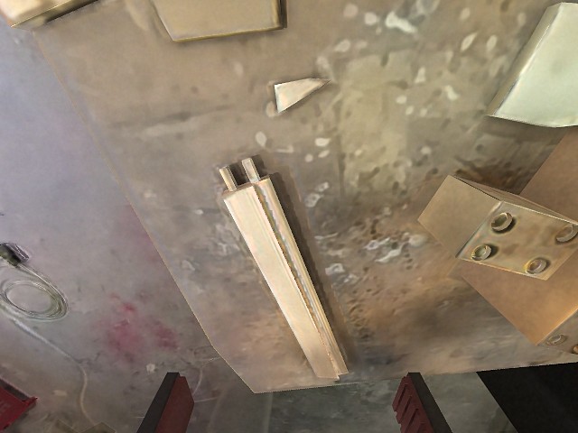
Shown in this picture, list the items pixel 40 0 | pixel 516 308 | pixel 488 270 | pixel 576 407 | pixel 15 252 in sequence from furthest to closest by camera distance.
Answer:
pixel 15 252 > pixel 576 407 > pixel 488 270 > pixel 516 308 > pixel 40 0

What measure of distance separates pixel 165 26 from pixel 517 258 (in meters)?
0.283

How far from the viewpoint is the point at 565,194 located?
0.569 ft

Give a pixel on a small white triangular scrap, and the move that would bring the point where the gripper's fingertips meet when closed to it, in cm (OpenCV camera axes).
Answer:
(292,89), offset (0.0, -15.5, 5.0)

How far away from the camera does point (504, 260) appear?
0.167 m

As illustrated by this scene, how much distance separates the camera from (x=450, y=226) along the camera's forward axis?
0.178 meters

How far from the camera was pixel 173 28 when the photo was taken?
0.144 m

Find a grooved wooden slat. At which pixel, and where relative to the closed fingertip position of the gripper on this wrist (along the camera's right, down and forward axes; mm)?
(262, 213), offset (-24, -70, 78)

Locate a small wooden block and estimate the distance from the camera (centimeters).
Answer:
(460, 207), 17.4 centimeters

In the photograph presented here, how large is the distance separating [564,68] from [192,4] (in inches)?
9.53

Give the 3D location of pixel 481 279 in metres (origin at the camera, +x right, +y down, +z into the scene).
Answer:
(0.184, 0.060, 0.220)

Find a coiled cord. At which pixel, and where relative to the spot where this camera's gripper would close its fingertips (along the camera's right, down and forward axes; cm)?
[14,255], offset (-126.7, 11.4, 95.8)

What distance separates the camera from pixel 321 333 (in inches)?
10.60

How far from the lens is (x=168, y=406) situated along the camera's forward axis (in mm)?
83

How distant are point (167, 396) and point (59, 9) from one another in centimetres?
21.8

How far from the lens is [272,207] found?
7.63 inches

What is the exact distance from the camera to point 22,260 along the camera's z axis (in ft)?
3.562

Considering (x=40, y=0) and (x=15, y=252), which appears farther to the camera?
(x=15, y=252)

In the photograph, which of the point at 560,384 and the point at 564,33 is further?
the point at 560,384

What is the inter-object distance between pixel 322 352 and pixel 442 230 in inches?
7.66

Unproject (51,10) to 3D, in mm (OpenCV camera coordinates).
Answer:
(-140, -122, 137)
